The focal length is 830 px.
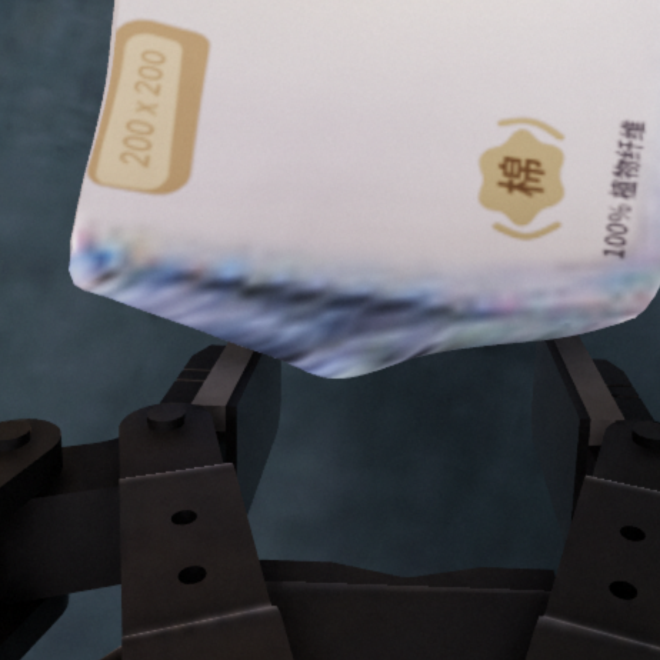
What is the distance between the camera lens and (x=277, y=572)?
92mm

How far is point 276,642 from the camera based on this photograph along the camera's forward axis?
69mm

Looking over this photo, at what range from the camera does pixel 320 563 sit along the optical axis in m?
0.094

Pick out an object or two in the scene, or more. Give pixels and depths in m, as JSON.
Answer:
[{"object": "wipes pack", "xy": [466, 25], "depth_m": 0.124}]

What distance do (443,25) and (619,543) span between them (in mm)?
81

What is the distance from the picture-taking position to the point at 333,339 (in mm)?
132

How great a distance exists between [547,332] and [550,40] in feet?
0.150

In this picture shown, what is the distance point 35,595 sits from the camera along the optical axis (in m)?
0.116

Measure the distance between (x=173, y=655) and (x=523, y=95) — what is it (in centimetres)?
9.2

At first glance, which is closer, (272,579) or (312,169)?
(272,579)

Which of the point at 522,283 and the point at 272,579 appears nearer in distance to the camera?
the point at 272,579

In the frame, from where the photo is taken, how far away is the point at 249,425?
0.135 metres

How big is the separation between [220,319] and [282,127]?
0.103 ft

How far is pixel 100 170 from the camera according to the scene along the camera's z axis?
130 millimetres

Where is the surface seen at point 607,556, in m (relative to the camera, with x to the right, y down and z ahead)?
(0.027, 0.021, 0.082)

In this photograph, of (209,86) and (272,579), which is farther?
(209,86)

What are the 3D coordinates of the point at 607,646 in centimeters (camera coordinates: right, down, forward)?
(2.2, 2.4, 6.8)

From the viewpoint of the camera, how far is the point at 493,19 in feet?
0.407
